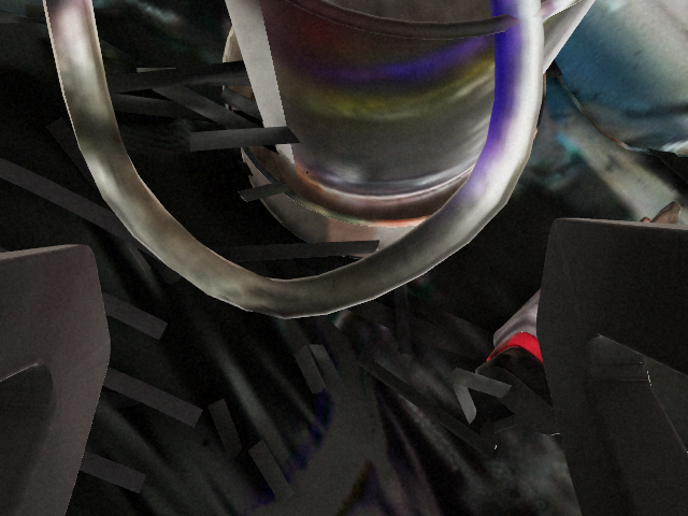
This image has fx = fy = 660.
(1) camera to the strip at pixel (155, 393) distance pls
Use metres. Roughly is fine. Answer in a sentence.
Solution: The distance between the lens and the strip at pixel (155, 393) is 0.27 metres.
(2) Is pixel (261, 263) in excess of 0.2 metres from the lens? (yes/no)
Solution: yes
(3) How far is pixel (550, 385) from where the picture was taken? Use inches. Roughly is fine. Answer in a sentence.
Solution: The range from the camera to pixel (550, 385) is 3 inches.
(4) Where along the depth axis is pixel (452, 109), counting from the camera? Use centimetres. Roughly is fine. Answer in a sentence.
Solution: Pixel (452, 109) appears at a camera distance of 21 centimetres.
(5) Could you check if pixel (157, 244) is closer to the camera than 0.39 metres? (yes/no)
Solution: yes
